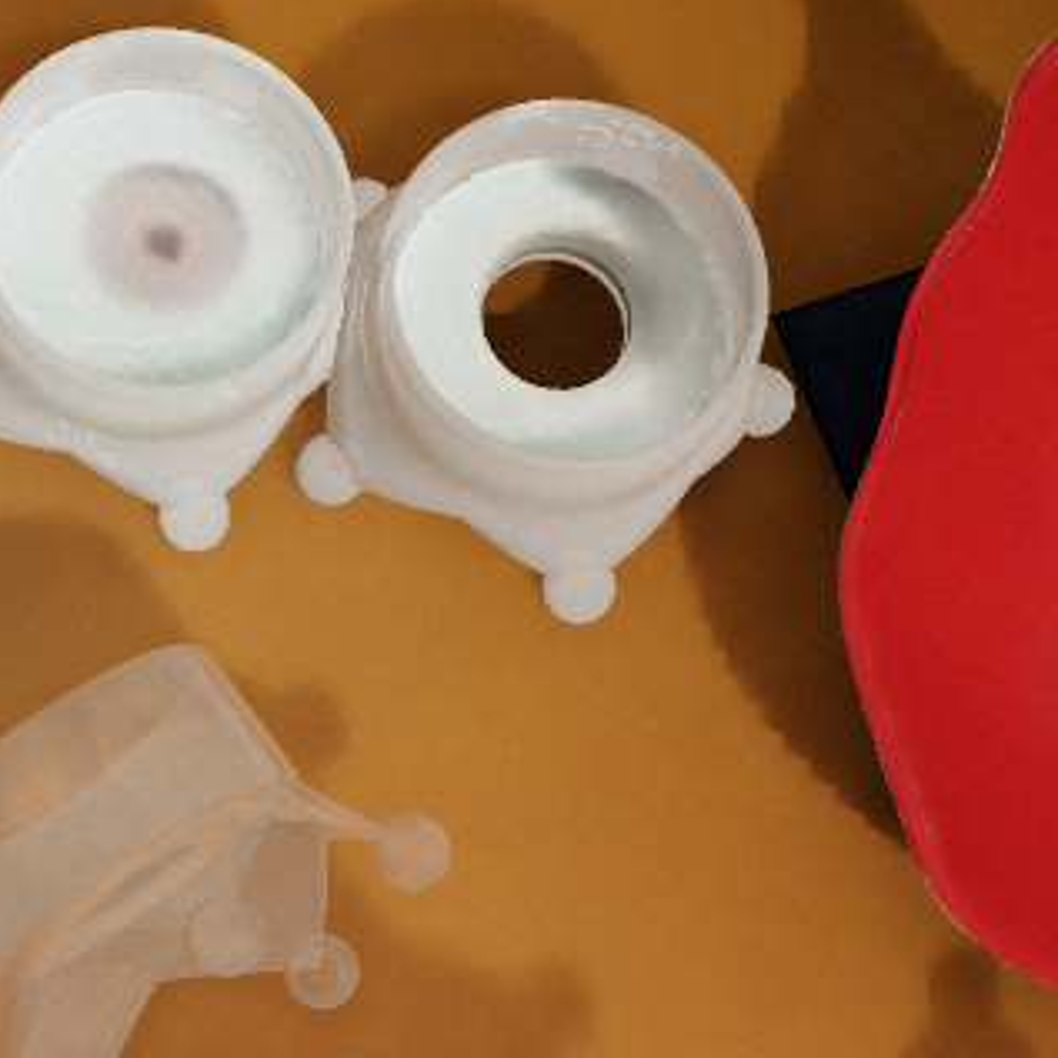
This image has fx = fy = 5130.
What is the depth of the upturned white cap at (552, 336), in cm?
51.8
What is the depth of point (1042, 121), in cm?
49.0
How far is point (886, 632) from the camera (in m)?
0.496
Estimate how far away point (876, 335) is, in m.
0.533
